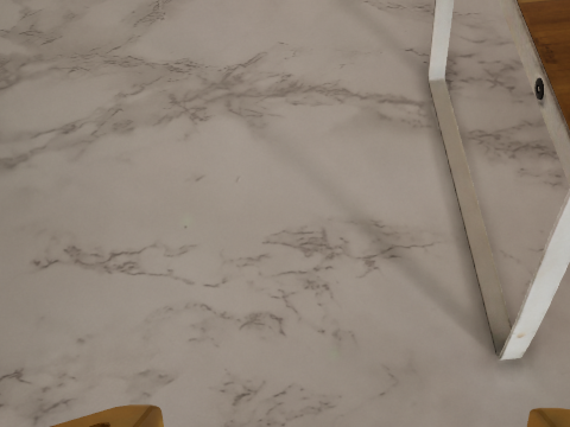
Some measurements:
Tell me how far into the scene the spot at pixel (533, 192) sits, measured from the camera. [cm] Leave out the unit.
38.2

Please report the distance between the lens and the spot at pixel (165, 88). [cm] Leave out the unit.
46.0

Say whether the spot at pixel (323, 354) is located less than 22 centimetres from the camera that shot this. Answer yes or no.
no

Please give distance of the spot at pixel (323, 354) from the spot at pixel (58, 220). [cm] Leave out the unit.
18.9

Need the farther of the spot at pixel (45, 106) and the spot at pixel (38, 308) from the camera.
spot at pixel (45, 106)

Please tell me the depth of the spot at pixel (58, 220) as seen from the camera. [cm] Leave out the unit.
40.6

